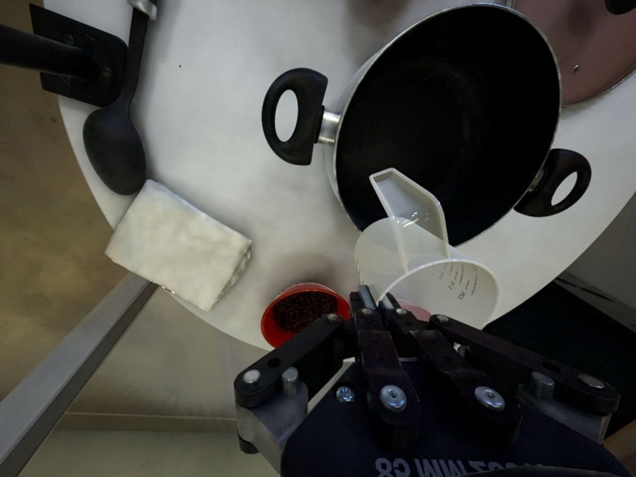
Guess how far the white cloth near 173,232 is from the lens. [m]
Around 0.337m.
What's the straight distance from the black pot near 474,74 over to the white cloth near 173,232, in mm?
It's about 455mm.
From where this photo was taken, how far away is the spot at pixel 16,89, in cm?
The depth is 80.9cm.
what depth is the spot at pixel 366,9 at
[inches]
That's 10.4in.
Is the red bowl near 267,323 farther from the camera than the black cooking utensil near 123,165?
Yep
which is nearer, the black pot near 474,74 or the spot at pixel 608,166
Pretty sure it's the black pot near 474,74.
